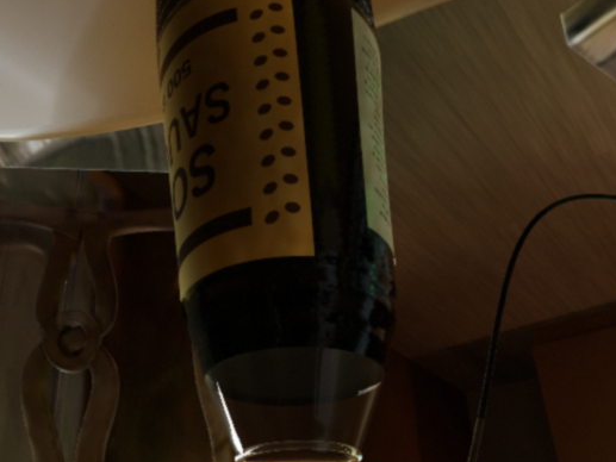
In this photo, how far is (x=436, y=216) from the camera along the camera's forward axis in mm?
1892

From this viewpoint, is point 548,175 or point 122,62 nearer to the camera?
point 122,62

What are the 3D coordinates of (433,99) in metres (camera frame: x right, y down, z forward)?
(0.254, -0.273, 1.513)

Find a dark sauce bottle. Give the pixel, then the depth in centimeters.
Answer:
(288,245), 14.5 centimeters

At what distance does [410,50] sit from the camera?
139.2 centimetres

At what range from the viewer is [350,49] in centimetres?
18.4

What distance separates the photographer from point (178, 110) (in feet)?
0.58

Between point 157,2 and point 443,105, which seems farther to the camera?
point 443,105

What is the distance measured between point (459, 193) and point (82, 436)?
49.05 inches

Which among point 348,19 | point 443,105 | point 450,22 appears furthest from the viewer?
point 443,105

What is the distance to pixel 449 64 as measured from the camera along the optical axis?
4.710 ft

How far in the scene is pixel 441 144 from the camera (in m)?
1.64

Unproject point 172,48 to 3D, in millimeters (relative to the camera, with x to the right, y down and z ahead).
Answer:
(-38, -51, 186)

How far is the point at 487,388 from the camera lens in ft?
1.50

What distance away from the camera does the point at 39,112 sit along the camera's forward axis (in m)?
0.37

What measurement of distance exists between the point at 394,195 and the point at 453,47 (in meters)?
0.48

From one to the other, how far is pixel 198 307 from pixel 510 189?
1.75 m

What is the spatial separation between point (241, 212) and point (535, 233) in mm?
1965
